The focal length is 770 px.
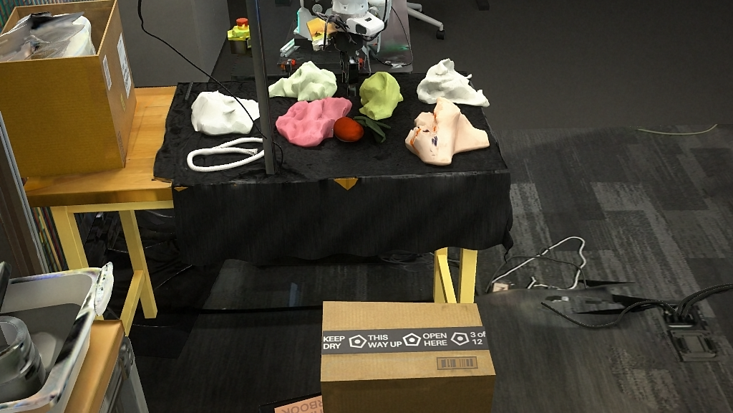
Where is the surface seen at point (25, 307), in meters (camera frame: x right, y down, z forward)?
(-0.587, 0.174, 1.326)

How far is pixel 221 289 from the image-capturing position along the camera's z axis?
2959 mm

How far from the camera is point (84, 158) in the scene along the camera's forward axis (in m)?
1.948

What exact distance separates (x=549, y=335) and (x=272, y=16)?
1.590 meters

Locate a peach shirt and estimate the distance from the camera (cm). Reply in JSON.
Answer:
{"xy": [434, 136], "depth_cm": 196.4}

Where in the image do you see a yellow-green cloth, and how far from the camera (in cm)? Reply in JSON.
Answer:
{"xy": [384, 97], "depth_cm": 215.4}

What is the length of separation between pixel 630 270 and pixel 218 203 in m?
1.768

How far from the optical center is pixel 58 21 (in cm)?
186.8

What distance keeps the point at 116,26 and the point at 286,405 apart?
1102 mm

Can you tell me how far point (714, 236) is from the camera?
3.152 meters

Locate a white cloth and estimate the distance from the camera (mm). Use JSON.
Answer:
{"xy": [429, 92], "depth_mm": 2261}

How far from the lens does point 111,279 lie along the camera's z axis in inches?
51.42

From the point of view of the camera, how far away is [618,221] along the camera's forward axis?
3254 mm

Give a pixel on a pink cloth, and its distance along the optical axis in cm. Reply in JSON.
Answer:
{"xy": [303, 125], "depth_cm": 205.3}

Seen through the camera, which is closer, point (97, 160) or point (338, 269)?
point (97, 160)

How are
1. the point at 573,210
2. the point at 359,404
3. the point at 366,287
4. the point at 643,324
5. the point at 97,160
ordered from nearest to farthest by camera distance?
the point at 359,404, the point at 97,160, the point at 643,324, the point at 366,287, the point at 573,210

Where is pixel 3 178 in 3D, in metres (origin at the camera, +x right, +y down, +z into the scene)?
(-0.587, -0.045, 1.248)

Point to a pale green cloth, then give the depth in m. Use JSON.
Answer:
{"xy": [302, 82], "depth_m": 2.246}

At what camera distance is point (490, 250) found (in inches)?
122.60

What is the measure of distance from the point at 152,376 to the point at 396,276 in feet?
3.193

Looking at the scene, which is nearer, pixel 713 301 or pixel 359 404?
pixel 359 404

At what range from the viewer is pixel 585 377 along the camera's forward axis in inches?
99.72
